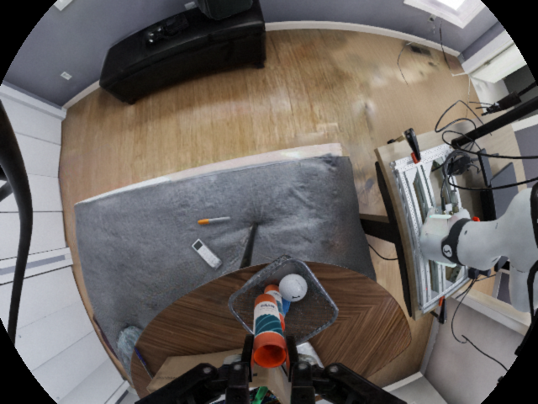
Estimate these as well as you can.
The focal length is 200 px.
From where the fingers are now, what move reaches the pen holder at pixel column 257, row 279? Give all three directions. Measure in cm. Answer: left 1.3 cm, up 3.7 cm and forward 6.1 cm
the golf ball at pixel column 287, row 289 less than 21 cm from the end effector fingertips Answer: yep
